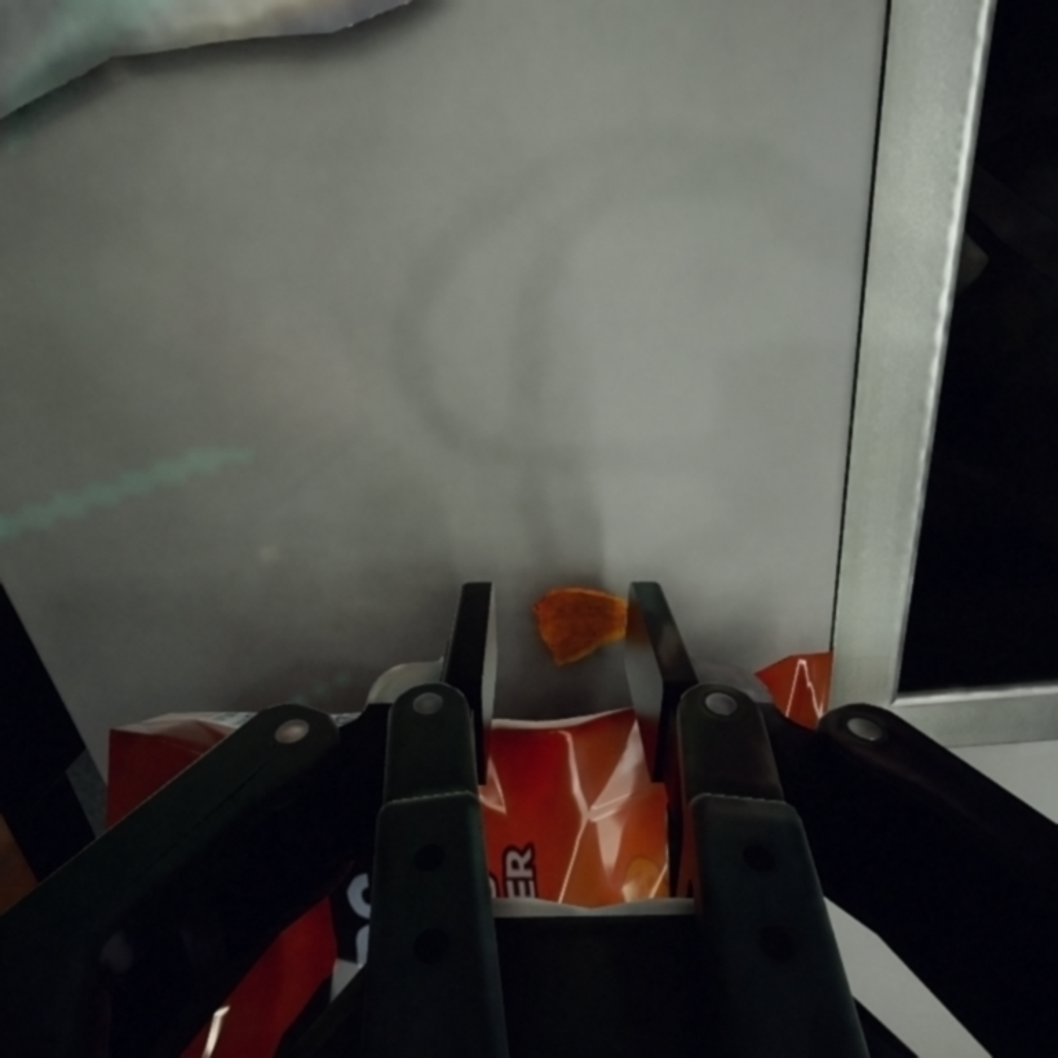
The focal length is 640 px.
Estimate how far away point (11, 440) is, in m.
0.142
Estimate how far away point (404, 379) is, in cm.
13.5
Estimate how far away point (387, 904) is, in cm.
6.1
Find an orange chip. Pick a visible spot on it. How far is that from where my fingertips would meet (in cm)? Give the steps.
Where the fingertips would meet: pixel (559, 619), depth ~ 14.0 cm
Orange chip: pixel (593, 624), depth ~ 15.7 cm
Forward = object depth - fingertip depth = 15.7 - 14.0 = 1.7 cm
Right of the fingertips ~ 0.9 cm
Down from the fingertips ~ 0.4 cm
Distance = sqrt(forward**2 + right**2 + down**2) = sqrt(1.7**2 + 0.9**2 + 0.4**2) = 2.0 cm
